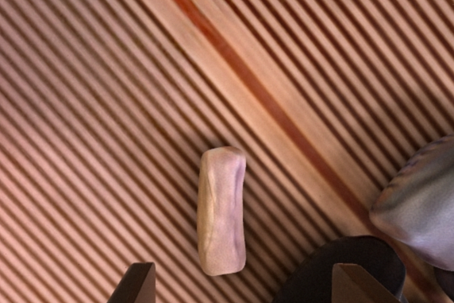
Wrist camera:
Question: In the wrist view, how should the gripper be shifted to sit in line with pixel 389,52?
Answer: Right 9.8 centimetres / up 9.6 centimetres.

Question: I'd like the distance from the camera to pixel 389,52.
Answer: 13.2 centimetres.

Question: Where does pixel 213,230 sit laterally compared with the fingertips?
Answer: Left 0.8 centimetres.

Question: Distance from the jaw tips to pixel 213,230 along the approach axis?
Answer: 4.6 centimetres.

